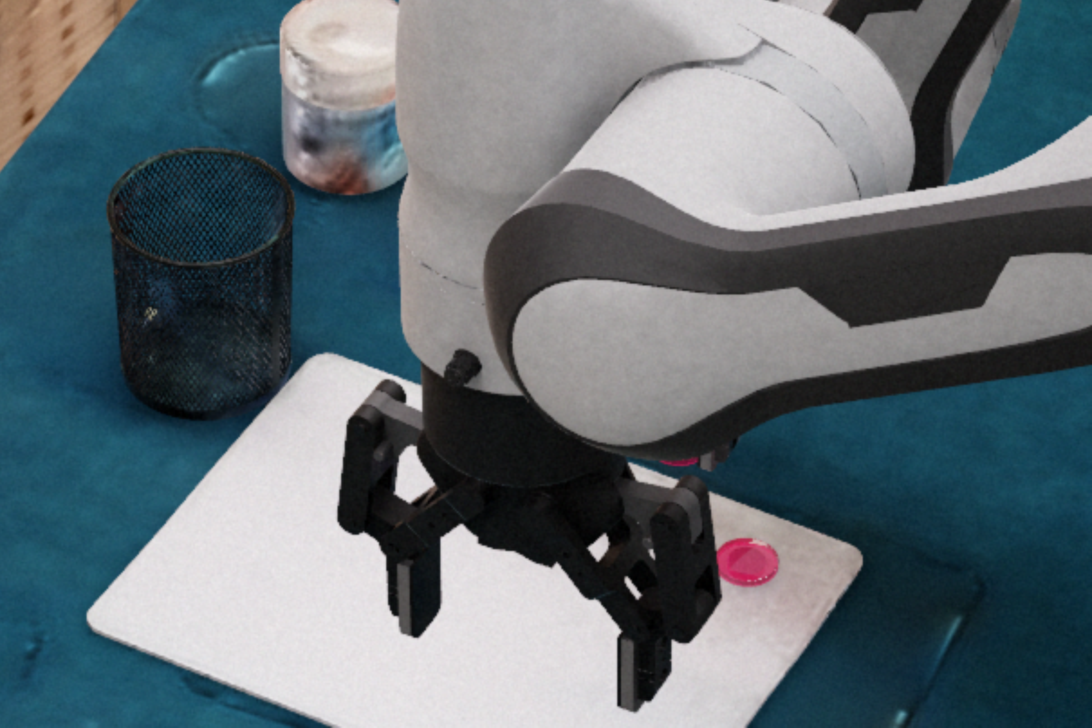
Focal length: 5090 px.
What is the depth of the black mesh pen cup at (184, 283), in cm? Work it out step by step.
Physical size ≈ 8.5 cm
Edges: (115, 283), (292, 283)
Apparent size = 292 - 115 = 177 px
Distance from the camera = focal length · physical size / apparent size = 5090 · 8.5 / 177 = 244.4 cm
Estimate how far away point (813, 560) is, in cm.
237.6
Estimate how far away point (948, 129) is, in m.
2.087
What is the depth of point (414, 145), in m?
1.744
